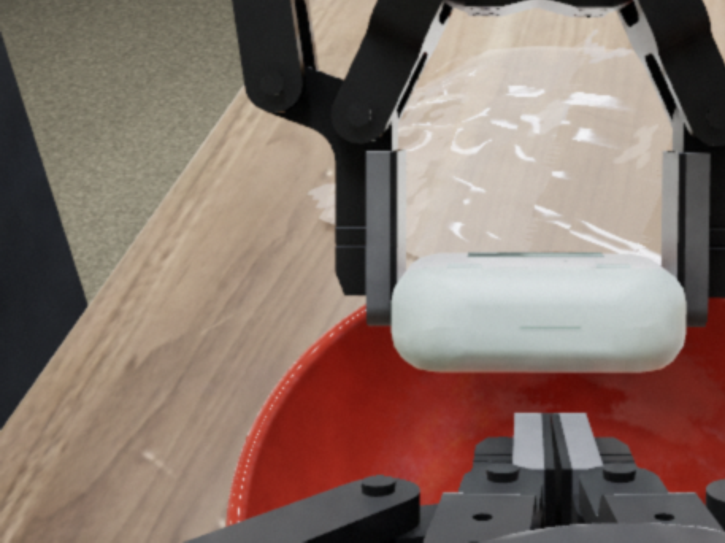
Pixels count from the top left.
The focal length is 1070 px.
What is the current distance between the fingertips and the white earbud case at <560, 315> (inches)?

1.2 inches

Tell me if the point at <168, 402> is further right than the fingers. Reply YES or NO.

NO

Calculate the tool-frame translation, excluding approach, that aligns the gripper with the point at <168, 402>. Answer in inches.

left: 4.7 inches, then down: 1.0 inches

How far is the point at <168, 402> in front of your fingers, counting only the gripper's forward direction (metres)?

0.150 metres

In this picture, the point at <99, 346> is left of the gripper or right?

left

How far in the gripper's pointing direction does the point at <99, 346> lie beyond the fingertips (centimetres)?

17.0 centimetres

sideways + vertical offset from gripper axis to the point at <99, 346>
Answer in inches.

left: 5.9 inches, then down: 0.4 inches

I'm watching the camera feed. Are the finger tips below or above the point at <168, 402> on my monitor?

below

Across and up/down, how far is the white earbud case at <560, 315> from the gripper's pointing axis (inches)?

right: 0.1 inches, then up: 1.1 inches

